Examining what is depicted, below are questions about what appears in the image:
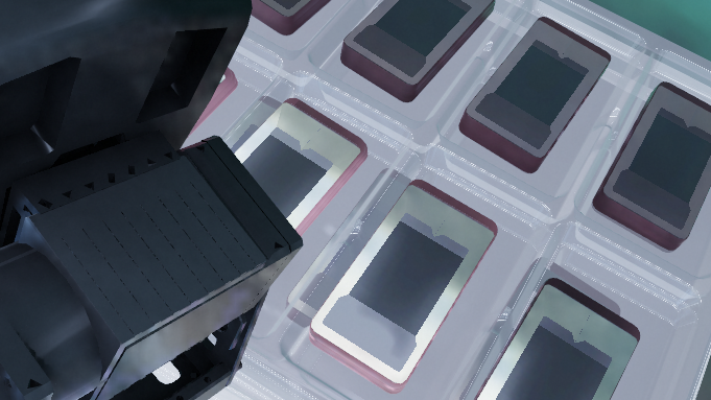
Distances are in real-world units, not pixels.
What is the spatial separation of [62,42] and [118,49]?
0.049 feet

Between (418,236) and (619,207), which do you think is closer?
(418,236)

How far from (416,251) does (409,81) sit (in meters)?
0.109

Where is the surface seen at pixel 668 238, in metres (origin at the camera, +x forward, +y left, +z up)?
(0.398, -0.169, -0.021)

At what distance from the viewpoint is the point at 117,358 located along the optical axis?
6.95 inches

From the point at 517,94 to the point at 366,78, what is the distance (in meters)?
0.088

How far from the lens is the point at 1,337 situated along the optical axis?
0.524ft

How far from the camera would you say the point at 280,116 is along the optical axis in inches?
15.90

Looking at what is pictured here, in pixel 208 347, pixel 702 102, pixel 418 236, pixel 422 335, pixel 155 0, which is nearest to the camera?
pixel 155 0

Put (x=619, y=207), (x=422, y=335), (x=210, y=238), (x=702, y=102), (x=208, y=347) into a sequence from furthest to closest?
(x=702, y=102)
(x=619, y=207)
(x=422, y=335)
(x=208, y=347)
(x=210, y=238)

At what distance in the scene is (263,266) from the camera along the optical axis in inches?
7.99

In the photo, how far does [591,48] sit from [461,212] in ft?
0.505

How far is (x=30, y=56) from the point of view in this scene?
5.84 inches

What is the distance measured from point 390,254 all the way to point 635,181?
0.488 ft

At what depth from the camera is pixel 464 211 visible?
1.260 ft

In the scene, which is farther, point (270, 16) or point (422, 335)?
point (270, 16)

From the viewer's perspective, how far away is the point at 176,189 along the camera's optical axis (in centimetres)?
19.8

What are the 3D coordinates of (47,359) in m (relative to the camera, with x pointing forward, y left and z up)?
(0.167, 0.068, -0.035)

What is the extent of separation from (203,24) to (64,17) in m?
0.037

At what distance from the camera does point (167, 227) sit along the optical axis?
0.626 feet

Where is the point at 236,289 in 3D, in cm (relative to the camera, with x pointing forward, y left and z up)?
(20.1, 3.2, -2.4)

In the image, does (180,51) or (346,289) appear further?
(346,289)

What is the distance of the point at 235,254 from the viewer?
0.642 feet
